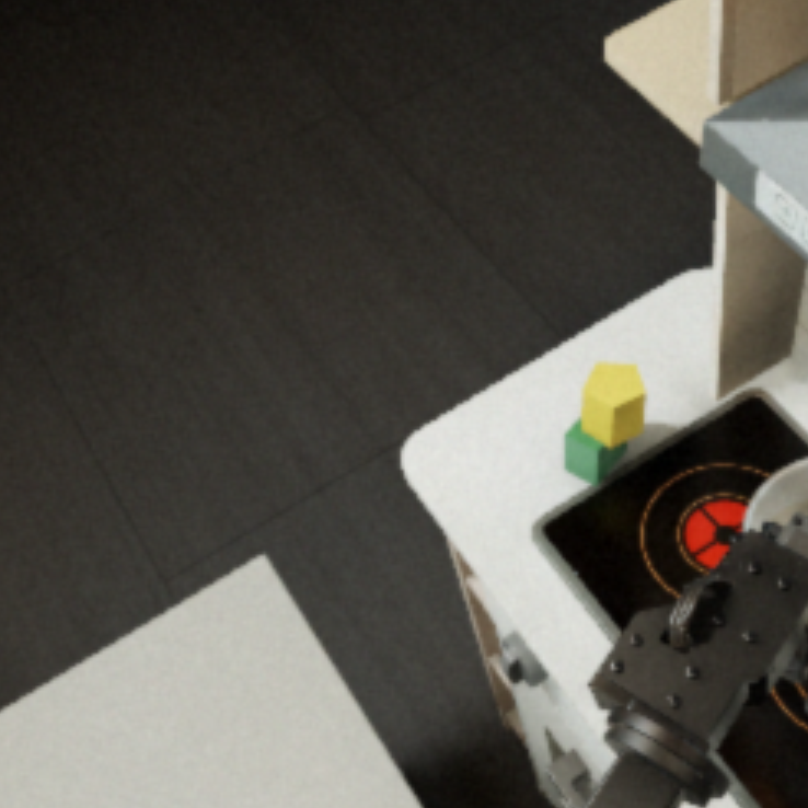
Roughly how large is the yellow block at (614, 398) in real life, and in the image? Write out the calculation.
Physical span: about 5.4 cm
Opposite edges: (614, 361), (614, 445)
Span in pixels = 445 - 361 = 84 px
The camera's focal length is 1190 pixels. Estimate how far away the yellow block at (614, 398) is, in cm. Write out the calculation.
Depth = focal length * physical span / span in pixels = 1190 * 5.4 / 84 = 76.5 cm
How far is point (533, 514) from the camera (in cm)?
79.7
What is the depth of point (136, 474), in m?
1.553
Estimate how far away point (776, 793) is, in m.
0.677
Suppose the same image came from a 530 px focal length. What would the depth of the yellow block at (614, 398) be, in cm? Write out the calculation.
Depth = focal length * physical span / span in pixels = 530 * 5.4 / 84 = 34.1 cm
